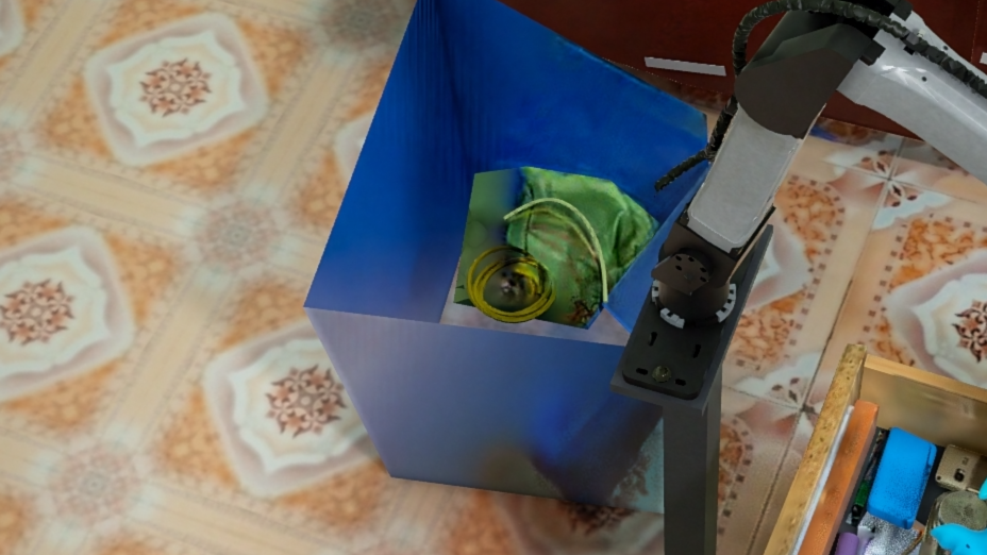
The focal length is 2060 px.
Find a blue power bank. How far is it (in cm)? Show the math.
Position in the image: (897, 494)
Edges: (877, 470), (925, 486)
Size in the image = √((925 − 877)² + (486 − 470)²) = 51 px
Real size ≈ 4.4 cm
Depth = focal length × real size ÷ size in the image = 2060 × 4.4 ÷ 51 = 177.7 cm
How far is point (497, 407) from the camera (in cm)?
235.2
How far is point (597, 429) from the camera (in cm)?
235.7
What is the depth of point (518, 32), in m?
2.468
